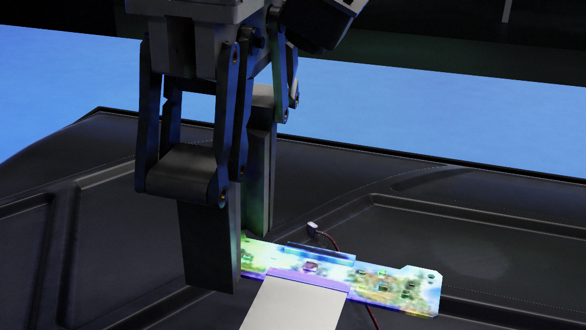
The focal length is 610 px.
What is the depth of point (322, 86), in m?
0.737
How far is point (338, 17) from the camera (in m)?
0.216
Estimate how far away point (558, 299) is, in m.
0.343
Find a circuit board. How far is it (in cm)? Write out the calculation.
Position in the image: (312, 286)
Edges: (257, 281), (441, 284)
Size in pixels = sqrt((441 - 257)^2 + (284 - 281)^2) = 184 px
Physical size ≈ 8.4 cm
Distance = focal length * physical size / size in pixels = 610 * 8.4 / 184 = 27.8 cm
